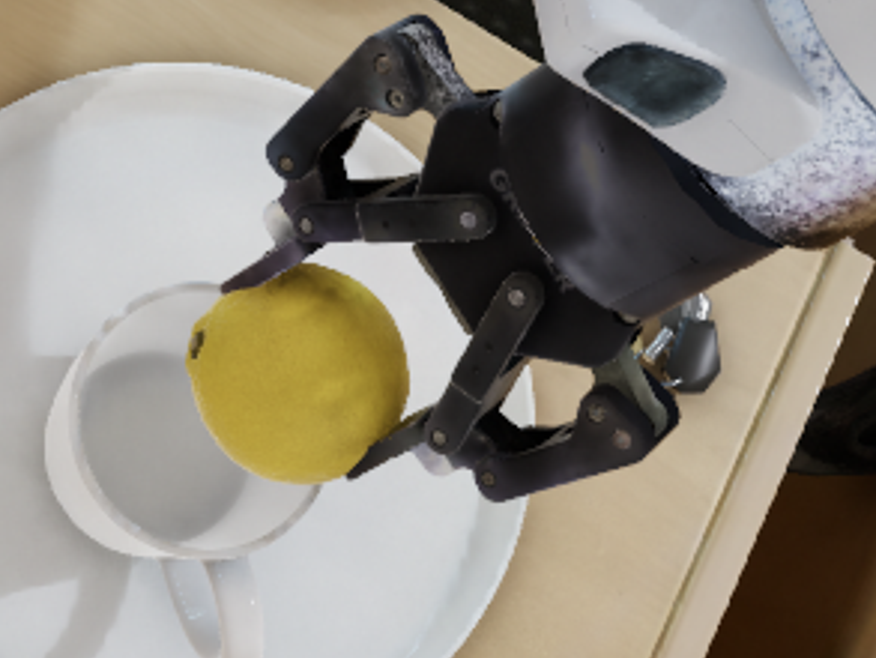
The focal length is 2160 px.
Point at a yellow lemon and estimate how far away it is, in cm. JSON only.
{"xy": [330, 399], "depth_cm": 64.1}
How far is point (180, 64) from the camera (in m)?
0.82
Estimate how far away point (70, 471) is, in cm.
72.1
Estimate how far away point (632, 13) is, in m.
0.49
